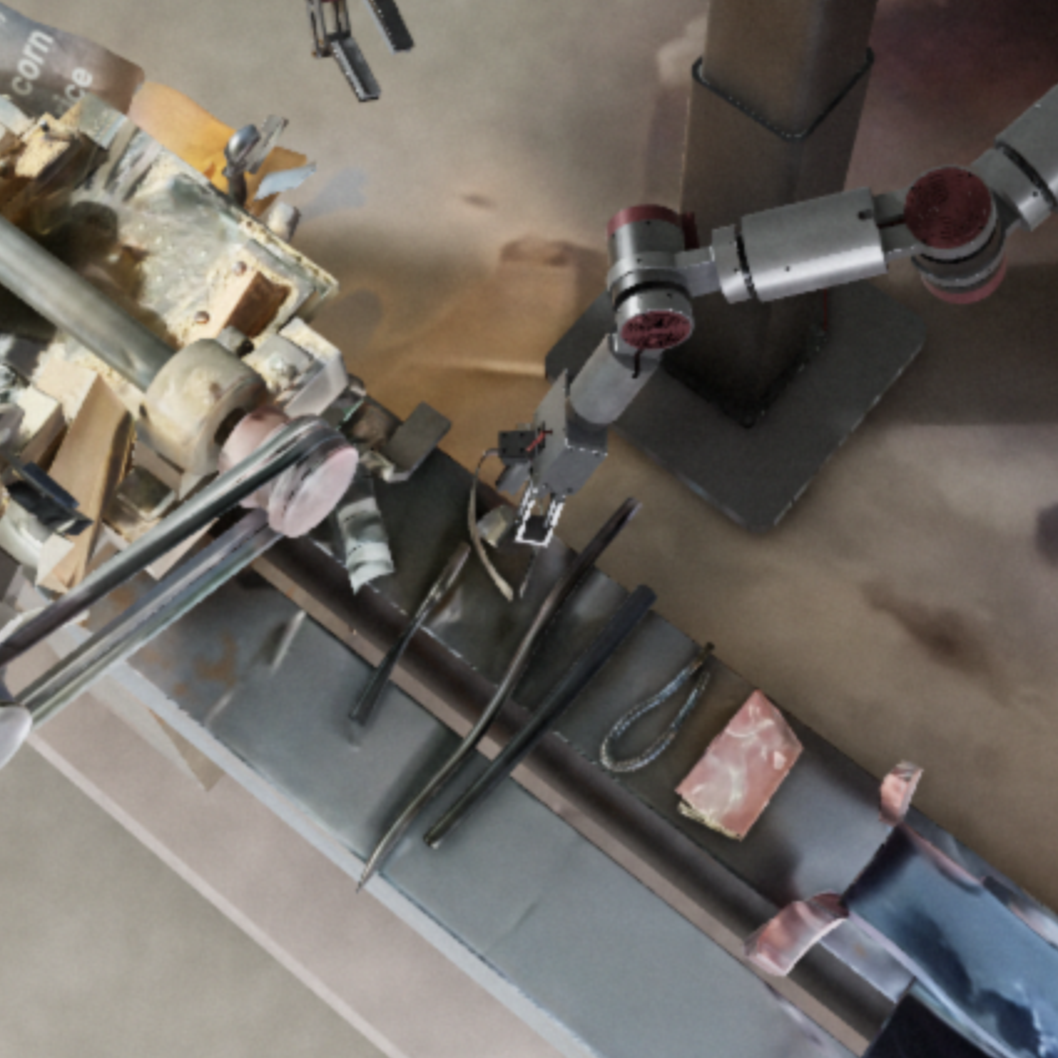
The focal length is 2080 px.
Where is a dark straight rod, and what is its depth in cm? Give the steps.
Position in the image: (466, 805)
Edge pixels: (430, 848), (651, 589)
Size in pixels = √((651 - 430)² + (848 - 589)²) = 340 px
True size ≈ 32.2 cm
Distance from the camera = focal length × true size / size in pixels = 2080 × 32.2 / 340 = 197.0 cm
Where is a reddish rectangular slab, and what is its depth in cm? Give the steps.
Position in the image: (730, 805)
Edge pixels: (702, 823), (781, 717)
Size in pixels = √((781 - 702)² + (823 - 717)²) = 132 px
True size ≈ 12.4 cm
Distance from the camera = focal length × true size / size in pixels = 2080 × 12.4 / 132 = 195.4 cm
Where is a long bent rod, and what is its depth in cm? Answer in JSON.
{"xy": [414, 805], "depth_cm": 192.8}
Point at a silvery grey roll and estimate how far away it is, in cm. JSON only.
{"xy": [352, 521], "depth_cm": 201.1}
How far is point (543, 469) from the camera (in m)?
1.856
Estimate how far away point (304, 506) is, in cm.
166.8
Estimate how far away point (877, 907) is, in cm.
183.0
